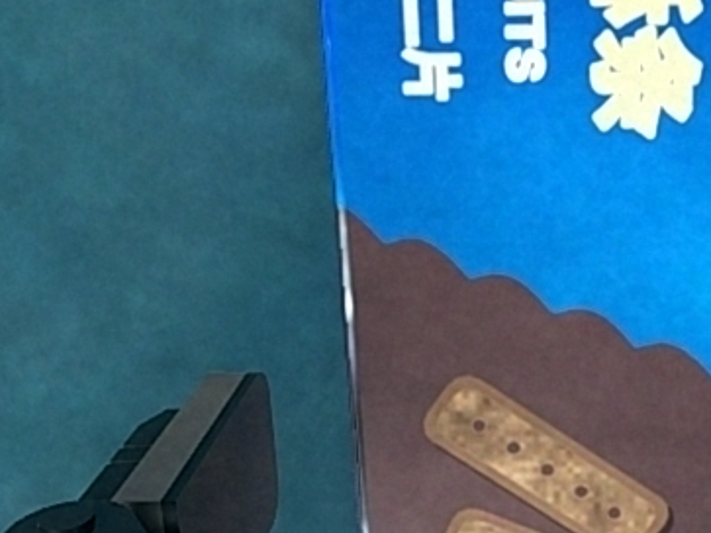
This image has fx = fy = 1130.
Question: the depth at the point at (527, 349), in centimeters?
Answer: 14.2 cm

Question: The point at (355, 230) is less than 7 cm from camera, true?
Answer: no

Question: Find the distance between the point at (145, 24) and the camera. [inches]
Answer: 7.4 in

